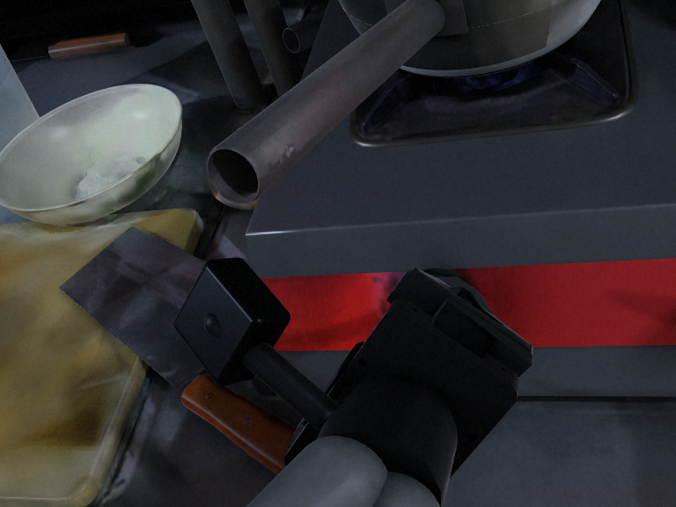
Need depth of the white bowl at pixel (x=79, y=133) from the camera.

It's about 84.9 centimeters away.

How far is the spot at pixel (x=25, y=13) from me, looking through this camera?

126.1 centimeters from the camera.

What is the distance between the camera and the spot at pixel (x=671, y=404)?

The spot at pixel (x=671, y=404) sits about 47.3 centimeters away.

